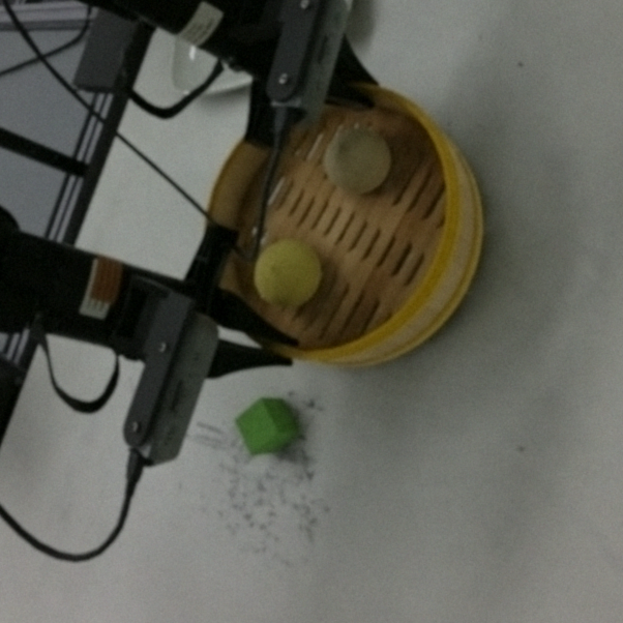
- Tell me how far it is between the yellow steamed bun located at (285, 273) and the green block located at (263, 423). I need it in centimetres. A rough figure will do. Tell me briefly.
- ~13 centimeters
- How far is the point at (367, 119) from where the picture was taken in centimetres? A rough figure will do. Answer in a sentence.
- It's about 47 centimeters away.
- Please report the distance between the lens and the green block located at (263, 423). I need it in centimetres. A rough figure will do. Tell me briefly.
- Somewhere near 49 centimeters.
- what is distance of the point at (175, 152) to the camera
I need it in centimetres. A rough figure will do. Tell me briefly.
- 64 centimeters, roughly.
